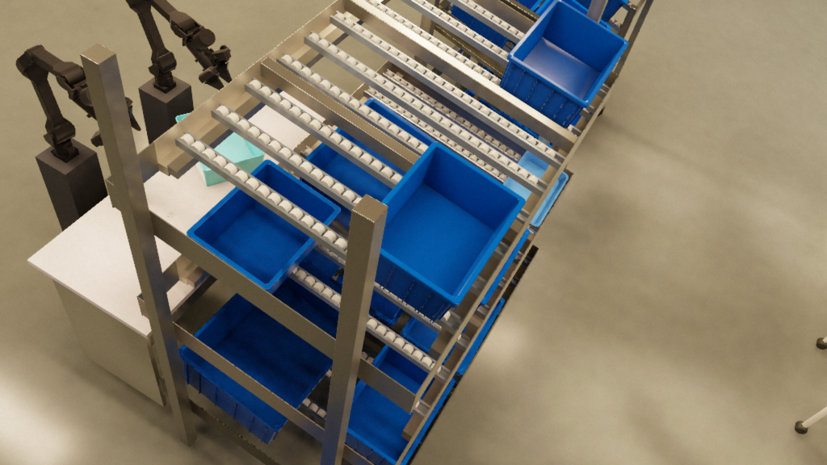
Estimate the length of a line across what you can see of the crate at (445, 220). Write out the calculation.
Actual size ≈ 29.0 cm
Edges: (383, 198), (484, 264)
Size in pixels = √((484 - 383)² + (264 - 198)²) = 121 px
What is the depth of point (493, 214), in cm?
191.2
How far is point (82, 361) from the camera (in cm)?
276.6
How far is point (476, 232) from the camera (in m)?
1.93
